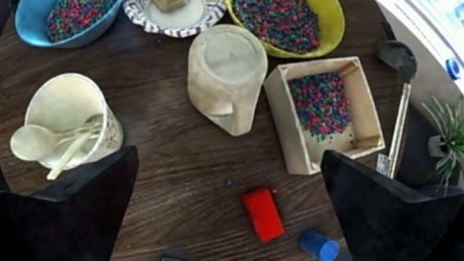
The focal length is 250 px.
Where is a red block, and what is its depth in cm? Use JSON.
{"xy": [270, 227], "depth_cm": 28.8}
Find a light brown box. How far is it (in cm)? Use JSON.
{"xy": [325, 89], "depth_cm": 31.9}
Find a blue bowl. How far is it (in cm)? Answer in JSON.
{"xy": [52, 19], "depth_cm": 28.5}
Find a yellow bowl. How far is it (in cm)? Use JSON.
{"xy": [290, 0], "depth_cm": 31.5}
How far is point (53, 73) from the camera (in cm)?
29.8
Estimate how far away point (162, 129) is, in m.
0.310
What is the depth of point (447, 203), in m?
0.041
